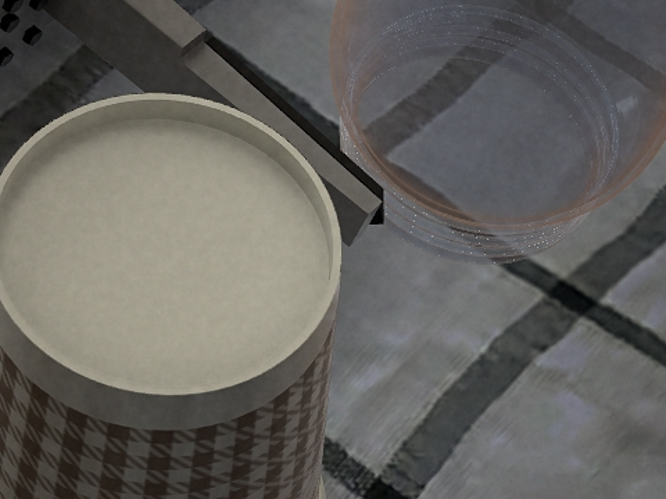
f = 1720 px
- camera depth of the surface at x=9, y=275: 234mm
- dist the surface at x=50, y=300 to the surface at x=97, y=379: 17mm
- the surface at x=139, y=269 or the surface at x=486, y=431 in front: The surface at x=139, y=269
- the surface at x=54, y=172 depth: 244mm
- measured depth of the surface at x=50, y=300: 233mm
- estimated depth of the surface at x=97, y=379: 222mm
